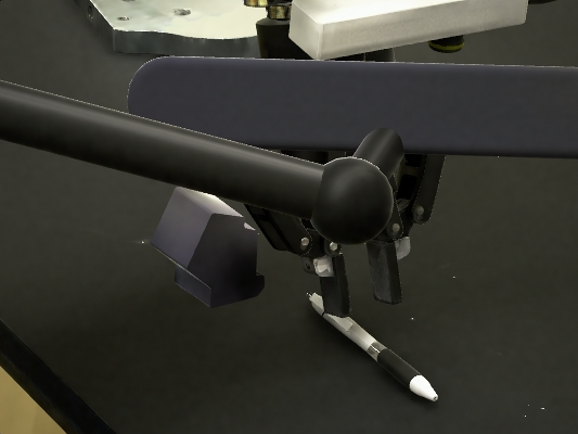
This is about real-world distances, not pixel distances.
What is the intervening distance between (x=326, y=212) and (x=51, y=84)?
95.5 centimetres

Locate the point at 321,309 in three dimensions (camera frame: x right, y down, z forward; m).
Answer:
(0.019, 0.055, 1.275)

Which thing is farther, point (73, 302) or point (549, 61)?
point (549, 61)

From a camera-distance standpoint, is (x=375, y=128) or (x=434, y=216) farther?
(x=434, y=216)

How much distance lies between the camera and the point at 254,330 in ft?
4.155

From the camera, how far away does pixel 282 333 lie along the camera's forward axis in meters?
1.263

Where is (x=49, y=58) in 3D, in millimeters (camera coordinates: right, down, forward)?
(-183, -121, 1636)

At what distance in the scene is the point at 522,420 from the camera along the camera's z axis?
3.872 ft

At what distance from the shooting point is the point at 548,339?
1.260 meters

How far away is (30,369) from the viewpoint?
4.108 feet

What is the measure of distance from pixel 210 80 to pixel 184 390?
0.523 meters

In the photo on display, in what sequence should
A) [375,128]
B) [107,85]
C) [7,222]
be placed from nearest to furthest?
[375,128]
[7,222]
[107,85]

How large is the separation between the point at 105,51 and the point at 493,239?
0.412 meters

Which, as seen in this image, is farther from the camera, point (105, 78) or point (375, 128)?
point (105, 78)

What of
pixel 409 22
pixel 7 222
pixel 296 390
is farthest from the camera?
pixel 7 222

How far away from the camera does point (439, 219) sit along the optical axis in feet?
4.586

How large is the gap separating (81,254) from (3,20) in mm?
409

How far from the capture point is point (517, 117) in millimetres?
691

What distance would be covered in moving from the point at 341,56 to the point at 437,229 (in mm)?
292

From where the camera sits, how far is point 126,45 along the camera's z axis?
164.0 centimetres

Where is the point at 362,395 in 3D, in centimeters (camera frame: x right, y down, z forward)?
(4.1, 10.0, 120.2)

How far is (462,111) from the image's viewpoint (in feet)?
2.276

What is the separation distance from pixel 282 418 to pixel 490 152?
0.509m
